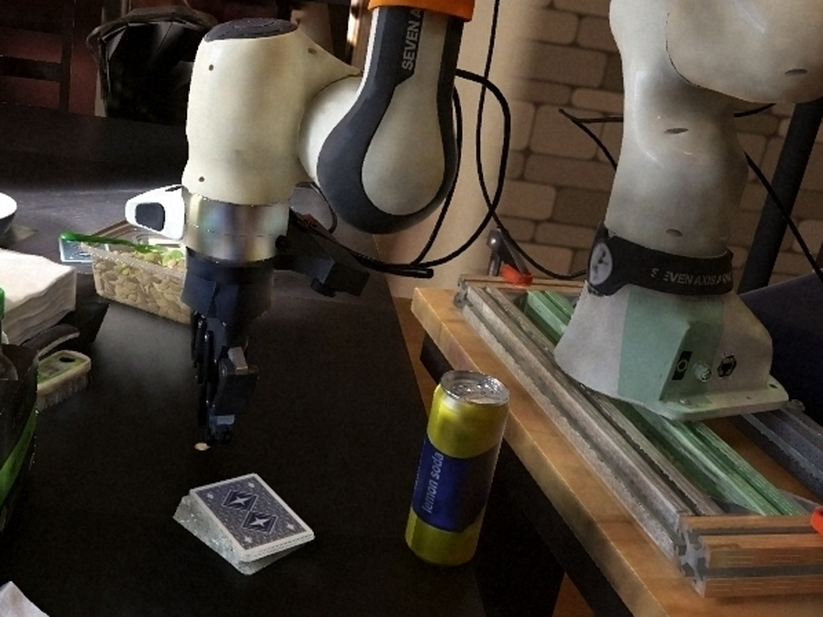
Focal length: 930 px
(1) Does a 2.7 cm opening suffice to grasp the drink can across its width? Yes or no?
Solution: no
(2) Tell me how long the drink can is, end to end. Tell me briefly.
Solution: The maximum extent of the drink can is roughly 15 cm.
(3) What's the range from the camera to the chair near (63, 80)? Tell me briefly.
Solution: The chair near (63, 80) sits 259 cm from the camera.
